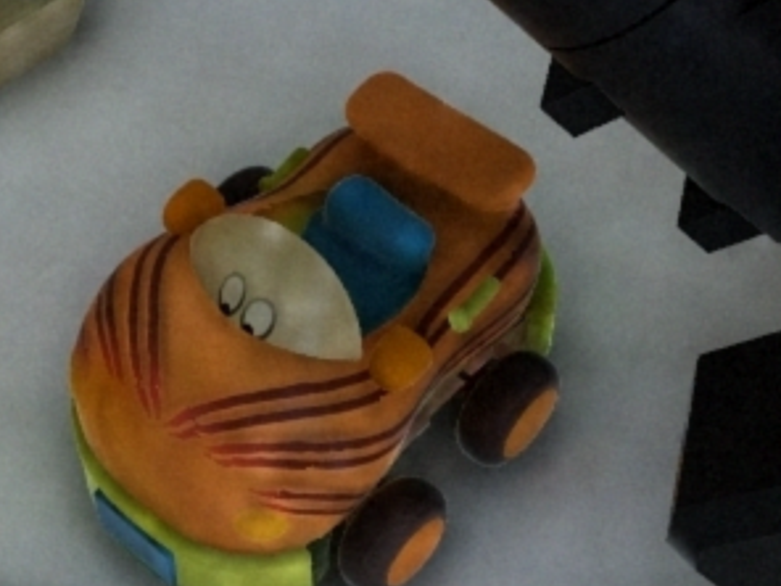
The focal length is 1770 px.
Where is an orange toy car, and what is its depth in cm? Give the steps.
Pixel: (291, 394)
Endpoints: (137, 561), (508, 141)
Size in the image = √((508 − 137)² + (561 − 141)²) = 560 px
Actual size ≈ 12.6 cm
Depth = focal length × actual size / size in the image = 1770 × 12.6 / 560 = 39.8 cm
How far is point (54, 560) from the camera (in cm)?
41.9
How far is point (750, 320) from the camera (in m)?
0.436
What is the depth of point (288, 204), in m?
0.414
